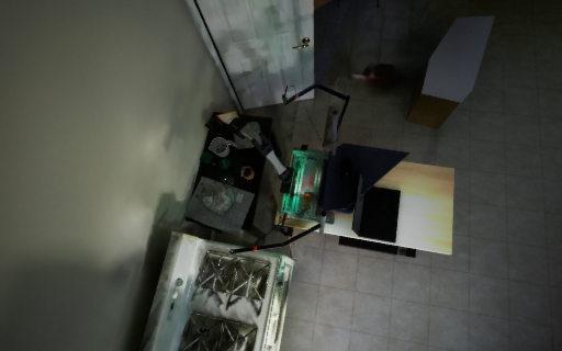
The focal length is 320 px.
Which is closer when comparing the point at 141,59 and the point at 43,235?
the point at 43,235

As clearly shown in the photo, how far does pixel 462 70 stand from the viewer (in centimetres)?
271.2

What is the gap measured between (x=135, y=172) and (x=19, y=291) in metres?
0.734

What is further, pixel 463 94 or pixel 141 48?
pixel 463 94

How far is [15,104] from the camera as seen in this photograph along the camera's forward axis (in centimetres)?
103.2

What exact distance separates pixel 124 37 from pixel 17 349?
4.352ft

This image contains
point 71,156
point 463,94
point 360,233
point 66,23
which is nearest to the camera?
point 66,23

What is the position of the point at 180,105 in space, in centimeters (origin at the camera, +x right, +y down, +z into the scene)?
(-65.7, -45.6, 210.1)

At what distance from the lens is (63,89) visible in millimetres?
1200

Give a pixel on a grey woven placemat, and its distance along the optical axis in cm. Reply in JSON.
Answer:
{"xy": [243, 201], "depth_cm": 237.1}

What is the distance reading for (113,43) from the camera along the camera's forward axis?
1.427 meters

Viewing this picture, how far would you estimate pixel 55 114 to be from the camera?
3.876ft

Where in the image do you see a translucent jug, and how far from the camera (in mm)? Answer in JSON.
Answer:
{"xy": [220, 144], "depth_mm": 2498}

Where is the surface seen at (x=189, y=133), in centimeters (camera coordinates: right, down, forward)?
(-65.0, -30.0, 227.8)

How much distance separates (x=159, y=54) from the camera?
1.790 metres

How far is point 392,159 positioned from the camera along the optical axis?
2.208 metres

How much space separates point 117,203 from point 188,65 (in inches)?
40.92

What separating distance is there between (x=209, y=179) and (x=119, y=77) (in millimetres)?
1094

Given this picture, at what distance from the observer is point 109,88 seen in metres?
1.436
